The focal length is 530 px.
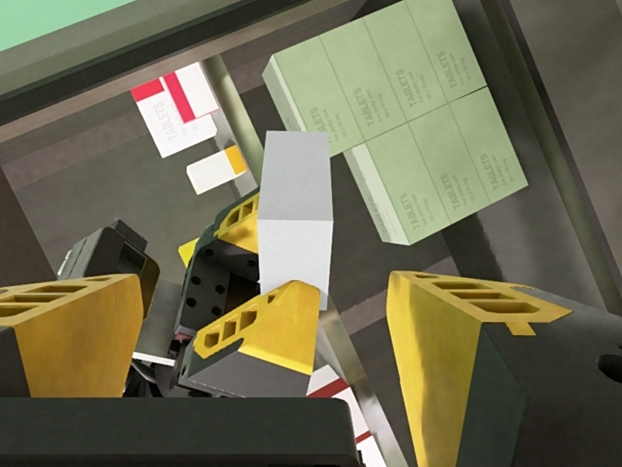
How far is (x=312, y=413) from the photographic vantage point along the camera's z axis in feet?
0.201

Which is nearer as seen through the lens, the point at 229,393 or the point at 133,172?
the point at 229,393

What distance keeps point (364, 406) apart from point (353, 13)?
0.662 meters

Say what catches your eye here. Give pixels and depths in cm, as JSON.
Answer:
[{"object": "small rectangular box", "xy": [287, 157], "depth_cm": 23.9}]

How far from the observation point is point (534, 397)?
72 mm

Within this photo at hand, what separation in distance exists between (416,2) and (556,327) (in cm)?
67.1

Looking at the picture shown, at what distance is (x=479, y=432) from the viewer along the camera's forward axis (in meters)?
0.088

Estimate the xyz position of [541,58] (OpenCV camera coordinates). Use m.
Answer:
(0.276, -0.210, 0.641)

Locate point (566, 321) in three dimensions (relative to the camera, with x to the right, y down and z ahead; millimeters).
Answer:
(41, 14, 87)

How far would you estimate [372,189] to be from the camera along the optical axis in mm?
714

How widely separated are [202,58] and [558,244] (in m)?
0.516

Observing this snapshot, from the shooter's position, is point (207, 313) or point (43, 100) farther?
point (43, 100)

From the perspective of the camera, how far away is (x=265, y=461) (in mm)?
56

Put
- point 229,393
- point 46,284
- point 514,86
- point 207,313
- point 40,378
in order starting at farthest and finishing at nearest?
1. point 514,86
2. point 207,313
3. point 229,393
4. point 46,284
5. point 40,378

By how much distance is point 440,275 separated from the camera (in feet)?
0.446

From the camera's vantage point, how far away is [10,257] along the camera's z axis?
0.711 meters

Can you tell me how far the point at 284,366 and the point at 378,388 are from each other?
836mm

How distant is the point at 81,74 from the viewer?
0.446 metres
